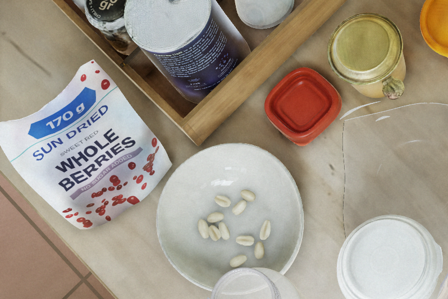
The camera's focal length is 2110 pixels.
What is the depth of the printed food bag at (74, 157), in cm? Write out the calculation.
True size ≈ 12.3 cm
Opposite edges: (33, 189), (135, 111)
Size in pixels = √((135 - 33)² + (189 - 111)²) = 128 px
Distance = focal length × true size / size in pixels = 2110 × 12.3 / 128 = 202.8 cm
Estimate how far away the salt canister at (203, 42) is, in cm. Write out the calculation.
True size ≈ 8.4 cm
Opposite edges: (164, 76), (230, 20)
Size in pixels = √((230 - 164)² + (76 - 20)²) = 87 px
Distance = focal length × true size / size in pixels = 2110 × 8.4 / 87 = 203.7 cm
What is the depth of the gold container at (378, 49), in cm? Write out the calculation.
True size ≈ 8.1 cm
Opposite edges: (363, 94), (370, 12)
Size in pixels = √((370 - 363)² + (94 - 12)²) = 82 px
Distance = focal length × true size / size in pixels = 2110 × 8.1 / 82 = 208.4 cm
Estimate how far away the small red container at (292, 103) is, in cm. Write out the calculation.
True size ≈ 6.8 cm
Opposite edges: (277, 129), (327, 80)
Size in pixels = √((327 - 277)² + (129 - 80)²) = 70 px
Distance = focal length × true size / size in pixels = 2110 × 6.8 / 70 = 205.0 cm
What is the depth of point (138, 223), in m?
2.09
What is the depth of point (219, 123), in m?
2.09
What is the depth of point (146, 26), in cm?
198.3
